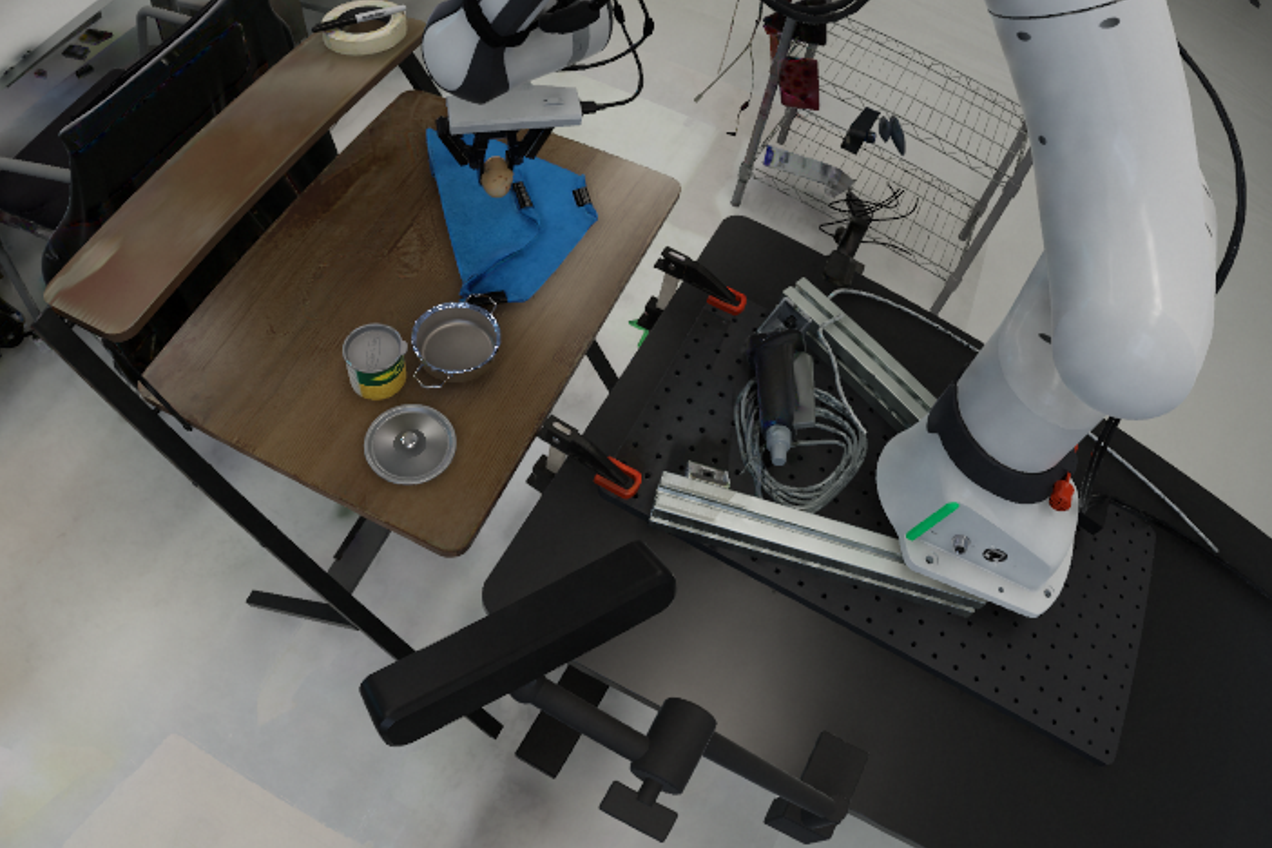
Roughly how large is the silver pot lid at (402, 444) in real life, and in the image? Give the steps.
Real span ≈ 9.8 cm
Edges: (364, 444), (456, 444)
Span in pixels = 456 − 364 = 92 px
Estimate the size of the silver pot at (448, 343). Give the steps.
Real span ≈ 9.9 cm
Edges: (413, 348), (499, 332)
Span in pixels = √((499 − 413)² + (348 − 332)²) = 87 px
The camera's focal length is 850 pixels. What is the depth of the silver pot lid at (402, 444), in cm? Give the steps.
Distance = focal length × real span / span in pixels = 850 × 9.8 / 92 = 90.5 cm
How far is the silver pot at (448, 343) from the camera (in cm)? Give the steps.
Distance = focal length × real span / span in pixels = 850 × 9.9 / 87 = 96.7 cm
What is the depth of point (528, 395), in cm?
92.6
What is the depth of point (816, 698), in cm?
71.3
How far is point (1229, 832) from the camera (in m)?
0.638
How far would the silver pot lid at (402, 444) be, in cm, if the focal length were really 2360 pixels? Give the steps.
Distance = focal length × real span / span in pixels = 2360 × 9.8 / 92 = 251.4 cm
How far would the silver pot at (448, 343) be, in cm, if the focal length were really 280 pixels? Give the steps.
Distance = focal length × real span / span in pixels = 280 × 9.9 / 87 = 31.9 cm
